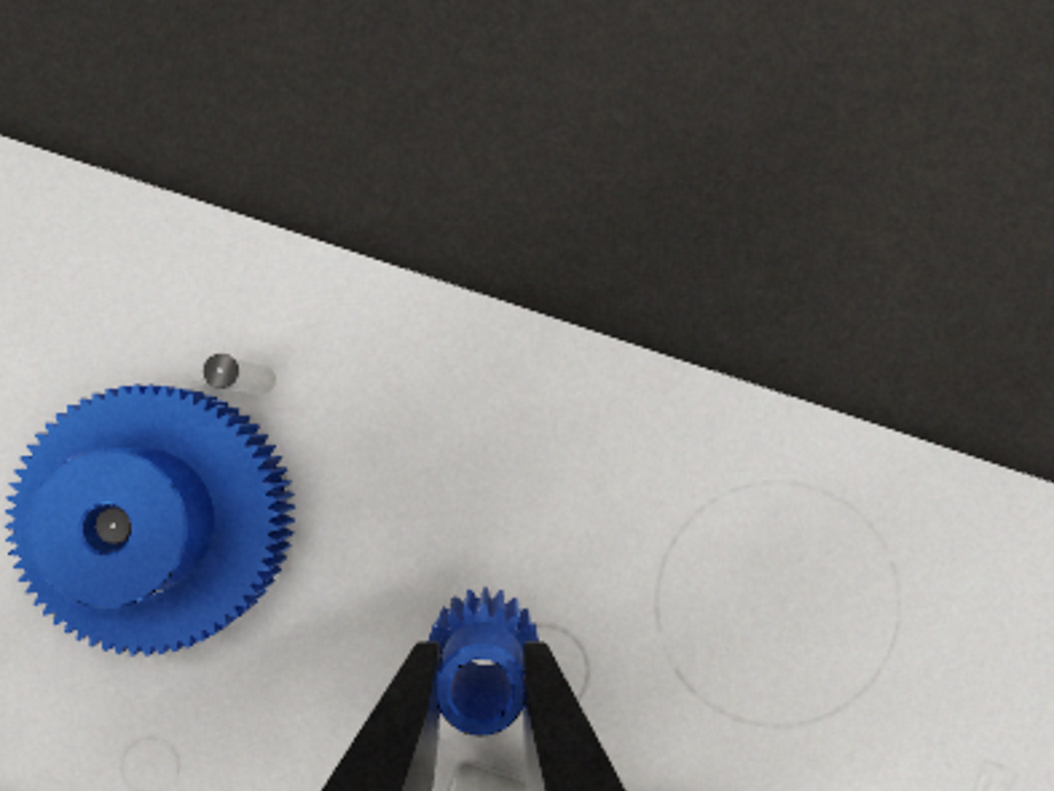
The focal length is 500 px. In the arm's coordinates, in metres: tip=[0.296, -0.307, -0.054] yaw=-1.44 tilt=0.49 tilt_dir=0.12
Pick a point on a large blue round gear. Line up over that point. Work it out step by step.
Large blue round gear: pixel (103, 591)
Spot straight below the gripper: (481, 598)
Offset right in the image ≈ -0.078 m
Offset up in the image ≈ 0.008 m
Image right, in the arm's axes = (cos(yaw), sin(yaw)) = (cos(-1.44), sin(-1.44)) = (0.130, -0.991)
Image up, in the arm's axes = (-sin(yaw), cos(yaw)) = (0.991, 0.130)
Move = offset right · image right + offset up · image up = -0.078 · (0.130, -0.991) + 0.008 · (0.991, 0.130) = (-0.002, 0.078) m
Goal = tip + move = (0.296, -0.307) + (-0.002, 0.078) = (0.294, -0.229) m
Length of the move = √((-0.002)² + 0.078²) = 0.078 m
Lined up before moving (within 0.02 m)? 0.078 ≥ 0.02, so no
